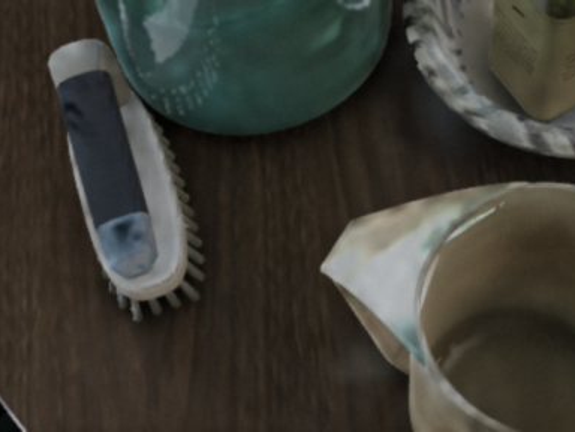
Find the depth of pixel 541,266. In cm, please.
roughly 30.9 centimetres
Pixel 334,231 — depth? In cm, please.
roughly 38.2 centimetres
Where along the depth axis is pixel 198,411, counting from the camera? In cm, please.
roughly 35.2 centimetres
